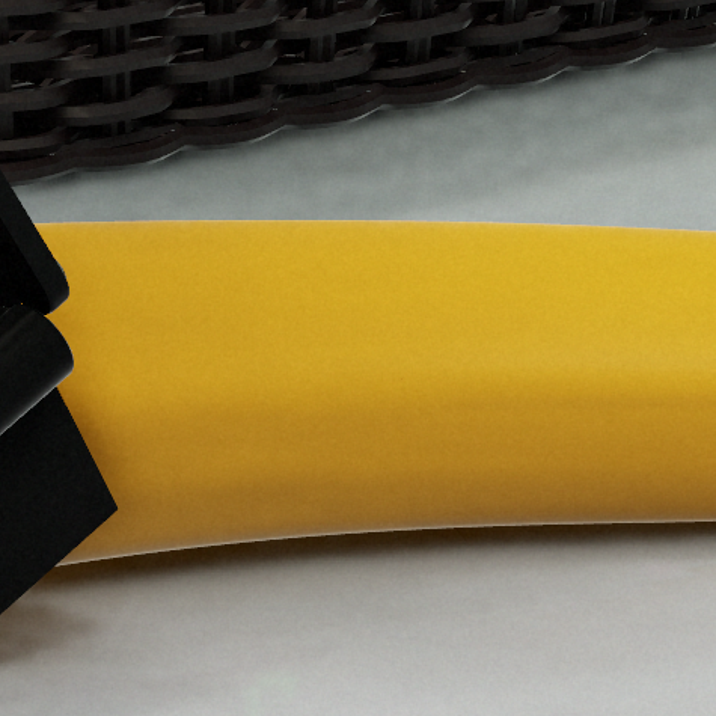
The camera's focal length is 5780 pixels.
Work out which of the spot at (5, 139) and the spot at (663, 356) is closer to the camera. Answer in a sentence. Of the spot at (5, 139) and the spot at (663, 356), nearest the camera position is the spot at (663, 356).
what depth is the spot at (594, 20) at
(in centimeters) Answer in a sentence. The distance from the camera to the spot at (594, 20) is 82.0 cm.
What's the as-the-crow-flies distance from the spot at (315, 146) to the spot at (403, 58)? (in centimeters) Reply in plain English. Straight-line distance, the spot at (315, 146) to the spot at (403, 58): 3.0 cm.
Guess how far the spot at (156, 659) is from the lens. (in centimeters) Answer in a sentence. Measured from the camera, the spot at (156, 659) is 53.9 cm away.
Tell me which of the spot at (403, 58) and the spot at (190, 257) sits nearer to the lens. Answer in a sentence. In this photo, of the spot at (403, 58) and the spot at (190, 257), the one closer to the camera is the spot at (190, 257).
Is the spot at (315, 146) more distant from the camera than 100 cm? Answer yes or no. no
Estimate, in the real 3D scene, the distance from the spot at (663, 356) to the spot at (190, 257). (in centimeters) Answer in a sentence. The estimated distance from the spot at (190, 257) to the spot at (663, 356) is 4.7 cm.
